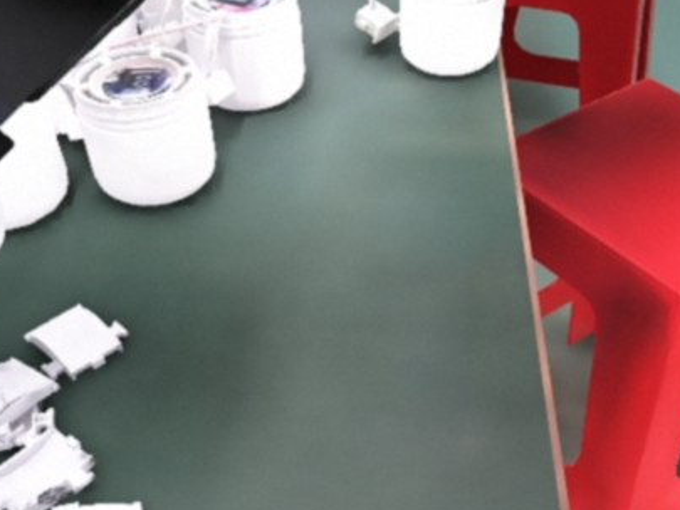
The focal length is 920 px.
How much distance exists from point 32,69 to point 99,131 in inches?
7.82

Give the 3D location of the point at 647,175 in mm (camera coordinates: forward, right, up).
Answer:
(913, 311, 81)

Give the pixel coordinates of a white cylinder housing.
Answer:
(125, 123)

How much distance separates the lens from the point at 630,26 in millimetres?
1318

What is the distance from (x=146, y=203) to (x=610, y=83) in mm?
1115

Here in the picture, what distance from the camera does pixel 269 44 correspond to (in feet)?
1.442

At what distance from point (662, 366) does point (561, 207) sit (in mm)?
179

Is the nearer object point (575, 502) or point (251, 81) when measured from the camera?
point (251, 81)

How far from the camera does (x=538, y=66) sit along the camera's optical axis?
1747 mm

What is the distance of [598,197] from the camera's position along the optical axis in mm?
888

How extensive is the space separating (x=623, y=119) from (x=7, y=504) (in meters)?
0.850

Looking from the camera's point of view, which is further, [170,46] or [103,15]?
[170,46]

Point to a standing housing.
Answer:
(225, 14)

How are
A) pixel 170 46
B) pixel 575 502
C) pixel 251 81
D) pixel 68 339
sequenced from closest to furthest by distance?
pixel 68 339 → pixel 251 81 → pixel 170 46 → pixel 575 502

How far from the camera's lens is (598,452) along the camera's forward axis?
36.73 inches

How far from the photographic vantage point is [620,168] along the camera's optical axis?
0.924 metres

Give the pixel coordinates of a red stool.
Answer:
[653,203]

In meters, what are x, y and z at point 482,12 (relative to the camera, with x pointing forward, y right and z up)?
(0.459, 0.071, 0.120)

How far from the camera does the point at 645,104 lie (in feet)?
3.330

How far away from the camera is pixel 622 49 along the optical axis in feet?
4.399
